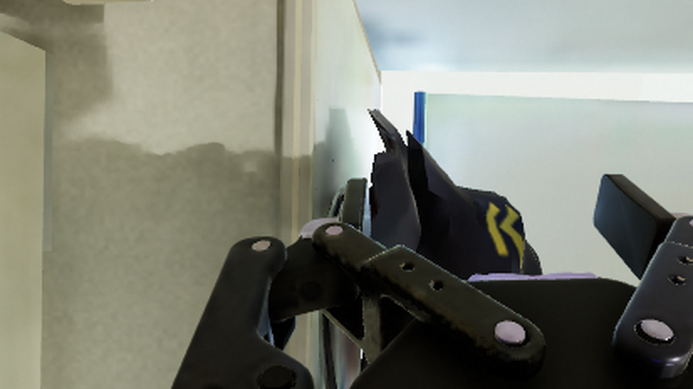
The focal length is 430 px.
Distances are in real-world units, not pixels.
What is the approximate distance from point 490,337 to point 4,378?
28.9cm

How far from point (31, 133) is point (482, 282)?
0.284 meters

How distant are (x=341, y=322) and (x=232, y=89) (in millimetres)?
193

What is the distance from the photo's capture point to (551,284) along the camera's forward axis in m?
0.090

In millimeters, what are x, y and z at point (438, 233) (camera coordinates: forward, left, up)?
(241, -57, -24)

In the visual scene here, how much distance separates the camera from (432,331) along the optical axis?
8.1cm

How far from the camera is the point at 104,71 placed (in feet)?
0.939

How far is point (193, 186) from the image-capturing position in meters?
0.271

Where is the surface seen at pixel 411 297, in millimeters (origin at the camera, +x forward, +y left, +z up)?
(82, -14, -21)

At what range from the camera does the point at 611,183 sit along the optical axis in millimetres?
138

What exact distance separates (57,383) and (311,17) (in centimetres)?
27.0

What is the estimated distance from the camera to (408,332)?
8.2 cm

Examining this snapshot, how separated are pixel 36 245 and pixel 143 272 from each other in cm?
6.2

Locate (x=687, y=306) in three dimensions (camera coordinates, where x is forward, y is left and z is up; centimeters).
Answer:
(7.0, -6.4, -2.1)

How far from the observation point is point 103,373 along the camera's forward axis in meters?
0.276

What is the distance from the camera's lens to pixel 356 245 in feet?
0.353

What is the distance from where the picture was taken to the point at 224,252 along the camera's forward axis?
26.5cm
